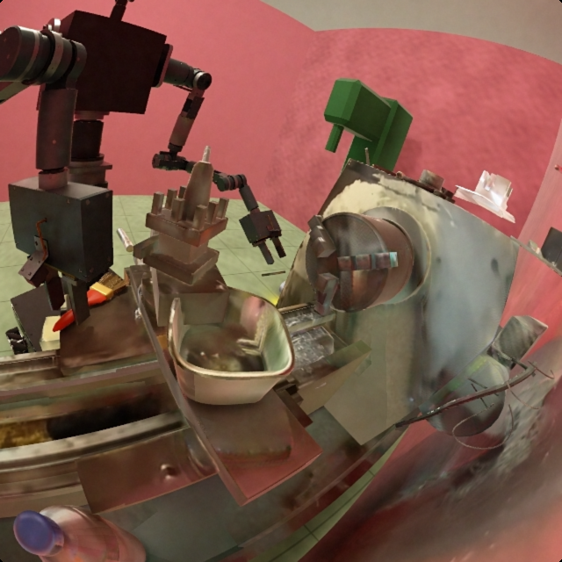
[request] i need the depth for the open metal container at (261, 350)
Report lengths in cm. Roughly is fine. Return JSON.
[reply] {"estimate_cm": 30}
[request] From the camera's point of view, is the red handled paint brush at (108, 288) or point (94, 207) farther away? Return JSON.
[reply] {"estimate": "red handled paint brush at (108, 288)"}
[request] Determine whether point (522, 375) is positioned farther from the camera than point (104, 172). Return JSON.
[reply] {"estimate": false}
[request] Figure out whether point (39, 114) or point (549, 235) is nearer the camera. Return JSON.
[reply] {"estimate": "point (39, 114)"}
[request] What's the range from the camera to point (60, 255) (cm)? Roughly is fine. Return JSON.
[reply] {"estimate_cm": 21}
[request] Need depth of point (109, 291) from the camera. Report lengths in cm. Roughly is fine. Return JSON.
[reply] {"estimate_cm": 35}
